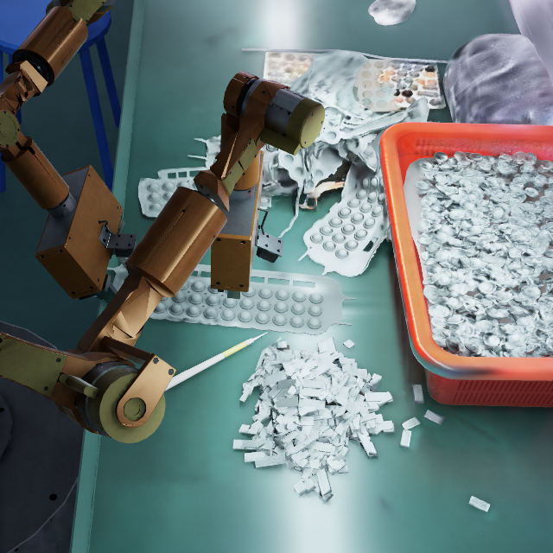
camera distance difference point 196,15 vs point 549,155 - 0.4m.
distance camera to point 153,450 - 1.2m.
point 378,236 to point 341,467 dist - 0.4m.
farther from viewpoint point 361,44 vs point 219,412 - Point 361,44.
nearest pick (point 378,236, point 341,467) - Point 341,467.
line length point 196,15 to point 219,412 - 0.9m.
